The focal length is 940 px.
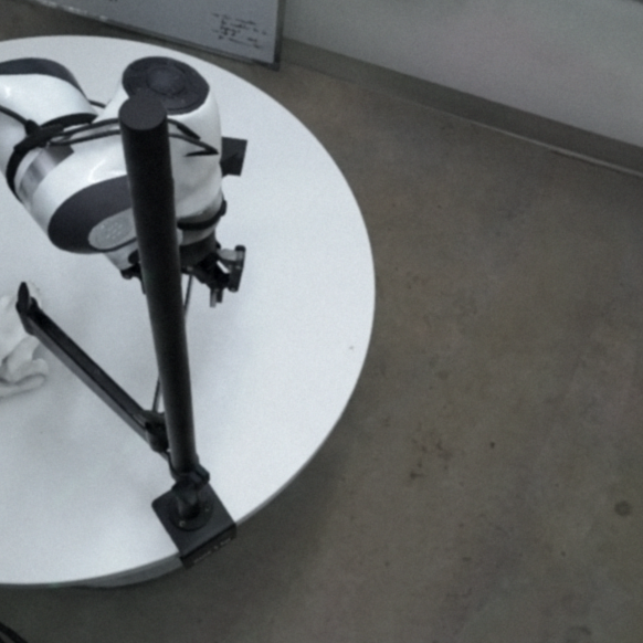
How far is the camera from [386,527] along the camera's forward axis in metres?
1.949

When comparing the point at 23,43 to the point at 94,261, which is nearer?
the point at 94,261

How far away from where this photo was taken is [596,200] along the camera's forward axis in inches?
95.04

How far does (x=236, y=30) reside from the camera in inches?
96.56

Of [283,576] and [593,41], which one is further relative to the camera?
[593,41]

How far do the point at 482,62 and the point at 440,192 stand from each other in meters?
0.335

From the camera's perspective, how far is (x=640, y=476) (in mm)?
2055

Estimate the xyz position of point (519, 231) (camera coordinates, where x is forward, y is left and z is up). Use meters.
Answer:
(2.344, -0.497, 0.226)

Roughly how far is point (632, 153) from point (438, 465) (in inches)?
39.85

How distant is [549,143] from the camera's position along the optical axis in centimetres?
248.1

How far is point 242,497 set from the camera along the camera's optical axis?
122.7cm

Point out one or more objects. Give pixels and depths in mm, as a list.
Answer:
- black rod stand (168,308): 709 mm

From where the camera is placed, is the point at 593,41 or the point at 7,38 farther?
the point at 7,38

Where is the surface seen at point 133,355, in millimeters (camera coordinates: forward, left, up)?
(1309, 260, -47)

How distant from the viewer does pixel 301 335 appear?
4.422 feet

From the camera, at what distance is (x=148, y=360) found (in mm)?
1308

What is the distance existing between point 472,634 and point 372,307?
0.835 m

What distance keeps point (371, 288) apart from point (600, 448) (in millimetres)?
938
